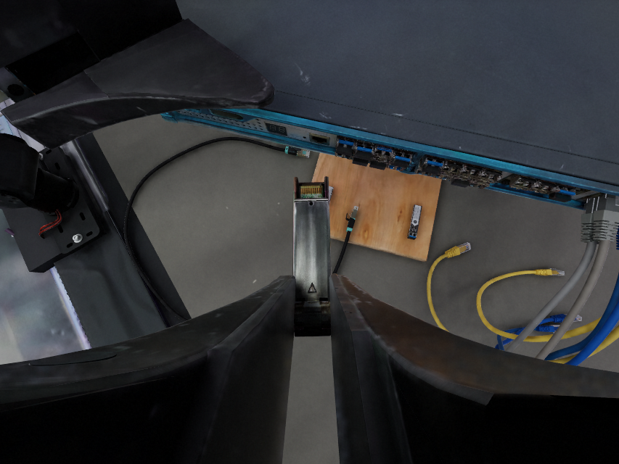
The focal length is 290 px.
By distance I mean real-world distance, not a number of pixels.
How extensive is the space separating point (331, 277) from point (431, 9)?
0.236m

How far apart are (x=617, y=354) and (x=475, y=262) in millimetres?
254

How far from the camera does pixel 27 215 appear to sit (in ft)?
1.693

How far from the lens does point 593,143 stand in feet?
0.635

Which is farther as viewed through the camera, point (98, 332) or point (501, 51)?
point (98, 332)

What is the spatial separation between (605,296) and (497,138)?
0.471 metres

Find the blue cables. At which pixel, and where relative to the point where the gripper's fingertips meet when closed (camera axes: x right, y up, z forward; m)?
(608, 325), offset (0.230, -0.059, 0.112)

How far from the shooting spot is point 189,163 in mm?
543

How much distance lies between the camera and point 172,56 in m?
0.148

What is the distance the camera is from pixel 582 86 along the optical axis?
0.655 ft

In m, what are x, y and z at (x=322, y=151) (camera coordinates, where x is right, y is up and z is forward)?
(0.012, 0.068, 0.240)

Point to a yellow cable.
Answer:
(514, 337)

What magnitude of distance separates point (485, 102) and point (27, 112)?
0.267 meters

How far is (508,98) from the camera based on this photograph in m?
0.200

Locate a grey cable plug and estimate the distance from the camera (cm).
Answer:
(607, 215), 19.9 cm

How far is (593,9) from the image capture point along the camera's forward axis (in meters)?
0.208

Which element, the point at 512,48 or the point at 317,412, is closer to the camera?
the point at 512,48

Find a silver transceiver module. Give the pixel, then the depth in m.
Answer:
[308, 241], 0.103 m

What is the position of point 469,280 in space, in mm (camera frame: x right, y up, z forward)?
(270, -81, 469)

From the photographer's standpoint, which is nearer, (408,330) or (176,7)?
(408,330)

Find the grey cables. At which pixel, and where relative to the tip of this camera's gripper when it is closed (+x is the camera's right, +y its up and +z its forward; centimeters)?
(551, 344), offset (20.5, -8.2, 13.5)

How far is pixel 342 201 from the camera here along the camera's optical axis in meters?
0.497

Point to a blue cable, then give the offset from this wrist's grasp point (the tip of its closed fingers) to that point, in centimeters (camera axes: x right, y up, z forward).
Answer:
(615, 298), offset (23.4, -3.8, 11.1)
